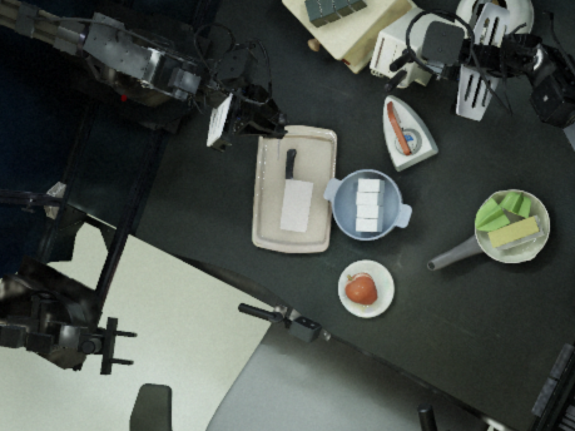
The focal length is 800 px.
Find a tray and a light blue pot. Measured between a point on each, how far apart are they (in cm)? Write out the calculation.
Tray: pixel (316, 169), depth ≈ 143.0 cm
Light blue pot: pixel (345, 187), depth ≈ 138.0 cm
Gap across the image ≈ 6.0 cm
Depth gap = 143.0 - 138.0 = 5.0 cm
Total distance = sqrt(gap across the image^2 + depth gap^2) = sqrt(6.0^2 + 5.0^2) = 7.8 cm
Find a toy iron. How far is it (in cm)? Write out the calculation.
Pixel: (407, 127)
Edges: (386, 97), (419, 162)
Span in pixels = sqrt((419 - 386)^2 + (162 - 97)^2) = 73 px
Actual span ≈ 12.2 cm
Distance = focal length * actual span / span in pixels = 800 * 12.2 / 73 = 133.7 cm
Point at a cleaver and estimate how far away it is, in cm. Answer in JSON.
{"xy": [301, 201], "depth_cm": 143.8}
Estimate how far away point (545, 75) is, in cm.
95.3
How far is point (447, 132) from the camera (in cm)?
134.3
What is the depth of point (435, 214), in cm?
135.6
